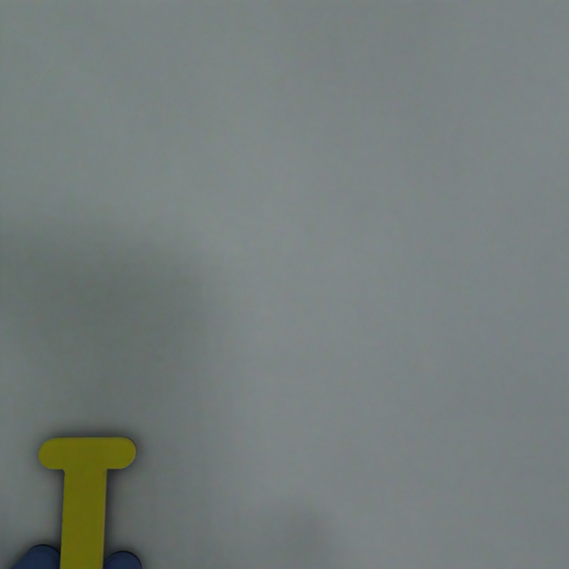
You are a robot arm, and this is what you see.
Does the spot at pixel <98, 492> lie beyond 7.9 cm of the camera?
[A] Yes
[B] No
A

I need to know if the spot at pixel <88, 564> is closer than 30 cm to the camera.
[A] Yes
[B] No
A

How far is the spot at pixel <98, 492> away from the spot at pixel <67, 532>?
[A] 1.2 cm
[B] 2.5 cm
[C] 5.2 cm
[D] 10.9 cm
A

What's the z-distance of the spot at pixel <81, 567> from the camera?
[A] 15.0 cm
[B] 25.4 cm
A

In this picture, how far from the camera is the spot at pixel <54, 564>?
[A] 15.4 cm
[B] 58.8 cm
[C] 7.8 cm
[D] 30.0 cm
A

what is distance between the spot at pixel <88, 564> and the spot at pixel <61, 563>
0.6 cm

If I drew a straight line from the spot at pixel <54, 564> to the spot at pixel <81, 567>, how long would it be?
0.8 cm

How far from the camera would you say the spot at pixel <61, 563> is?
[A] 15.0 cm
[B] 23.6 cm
A

